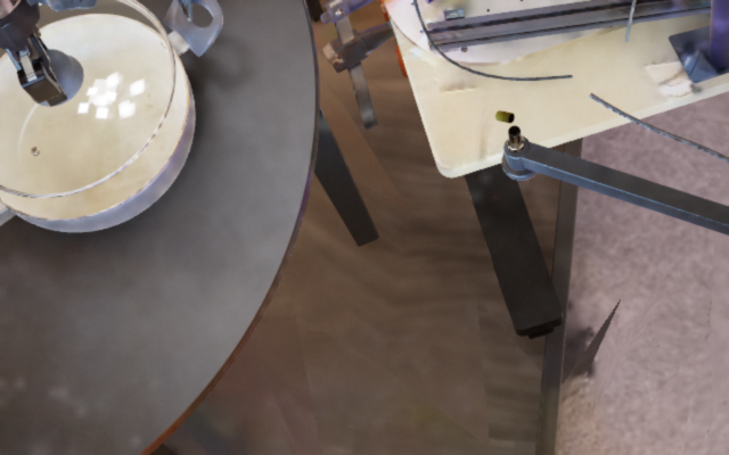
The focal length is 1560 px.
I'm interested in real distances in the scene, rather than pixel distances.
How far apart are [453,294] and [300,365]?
0.271 m

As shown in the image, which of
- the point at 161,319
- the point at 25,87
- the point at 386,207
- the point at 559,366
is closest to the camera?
the point at 25,87

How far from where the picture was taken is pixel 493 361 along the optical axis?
7.967 feet

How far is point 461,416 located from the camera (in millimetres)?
2401

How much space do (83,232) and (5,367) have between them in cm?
17.8

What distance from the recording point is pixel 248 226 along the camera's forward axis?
1.758m

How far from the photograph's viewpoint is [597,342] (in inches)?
94.85

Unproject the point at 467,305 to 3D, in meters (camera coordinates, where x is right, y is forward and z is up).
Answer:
(0.164, 2.474, -0.124)

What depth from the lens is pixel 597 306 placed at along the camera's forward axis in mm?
2433

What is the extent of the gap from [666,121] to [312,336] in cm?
67.6

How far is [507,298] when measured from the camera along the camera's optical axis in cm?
237.3

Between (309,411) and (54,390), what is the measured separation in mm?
782

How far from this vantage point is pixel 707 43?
5.711 ft

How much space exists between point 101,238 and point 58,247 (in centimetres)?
5.2

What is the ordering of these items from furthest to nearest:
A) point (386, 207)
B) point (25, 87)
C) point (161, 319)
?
1. point (386, 207)
2. point (161, 319)
3. point (25, 87)

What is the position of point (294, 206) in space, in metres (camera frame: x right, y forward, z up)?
(-0.079, 1.757, 0.024)

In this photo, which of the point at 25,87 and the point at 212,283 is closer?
the point at 25,87

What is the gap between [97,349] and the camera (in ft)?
5.677

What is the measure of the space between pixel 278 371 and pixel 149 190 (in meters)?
0.809

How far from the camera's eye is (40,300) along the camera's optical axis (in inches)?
69.61

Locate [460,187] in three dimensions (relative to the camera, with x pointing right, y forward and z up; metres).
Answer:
(0.158, 2.561, 0.067)

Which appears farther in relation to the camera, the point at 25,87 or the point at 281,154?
the point at 281,154

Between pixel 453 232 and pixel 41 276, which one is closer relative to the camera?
pixel 41 276
